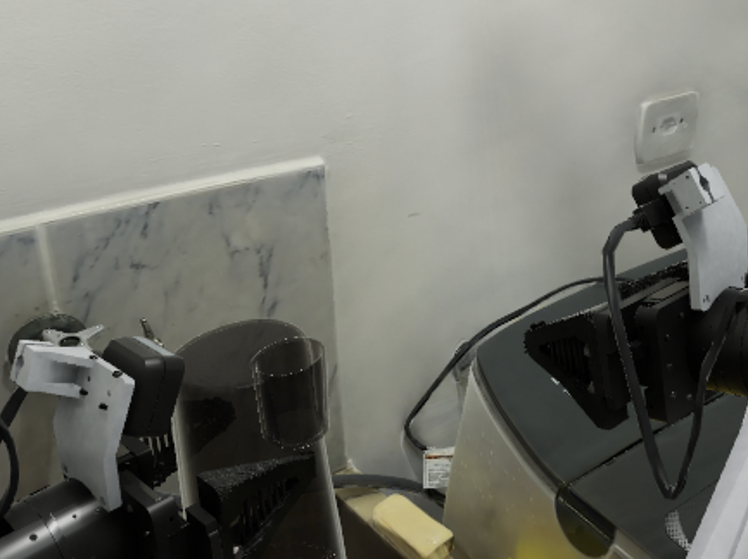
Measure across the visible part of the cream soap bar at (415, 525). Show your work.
Physical size ≈ 4.3 cm
Endpoints: (399, 548), (425, 512)
Apparent size = √((425 − 399)² + (548 − 512)²) = 44 px
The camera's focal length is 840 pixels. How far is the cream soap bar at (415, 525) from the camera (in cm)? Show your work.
Depth = focal length × physical size / apparent size = 840 × 4.3 / 44 = 82.1 cm
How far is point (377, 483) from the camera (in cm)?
89.5
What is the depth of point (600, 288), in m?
0.945
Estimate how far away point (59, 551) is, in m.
0.393
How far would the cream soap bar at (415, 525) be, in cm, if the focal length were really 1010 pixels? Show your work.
Depth = focal length × physical size / apparent size = 1010 × 4.3 / 44 = 98.7 cm
